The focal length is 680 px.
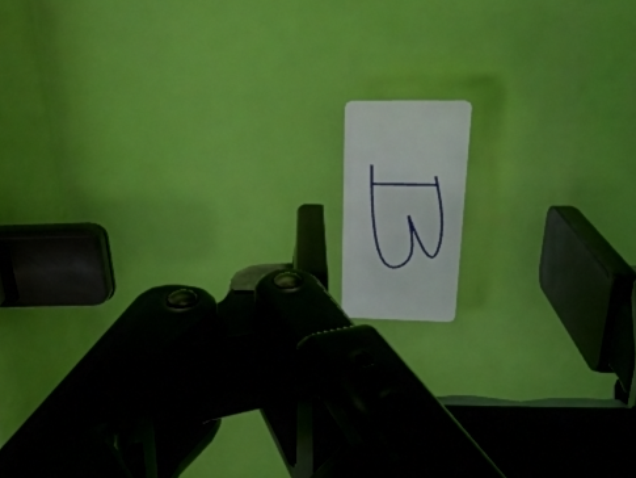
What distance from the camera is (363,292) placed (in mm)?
224

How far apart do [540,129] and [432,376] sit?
9.2 centimetres

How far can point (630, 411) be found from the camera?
9.5cm

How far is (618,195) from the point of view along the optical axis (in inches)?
8.18

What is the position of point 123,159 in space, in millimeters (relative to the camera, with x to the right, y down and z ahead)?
(-61, -26, 212)

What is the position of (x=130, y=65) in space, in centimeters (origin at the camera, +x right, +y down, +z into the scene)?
(-5.7, -5.3, 19.9)

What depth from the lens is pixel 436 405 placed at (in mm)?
85

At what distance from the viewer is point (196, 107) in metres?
0.203

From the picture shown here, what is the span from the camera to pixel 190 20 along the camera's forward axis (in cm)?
19.2

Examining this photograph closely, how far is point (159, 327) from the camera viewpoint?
0.107 meters

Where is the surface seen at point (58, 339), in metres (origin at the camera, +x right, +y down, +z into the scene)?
(-0.084, 0.032, 0.221)

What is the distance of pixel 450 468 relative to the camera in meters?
0.076

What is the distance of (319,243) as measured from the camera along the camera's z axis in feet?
0.459

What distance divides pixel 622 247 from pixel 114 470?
0.180m
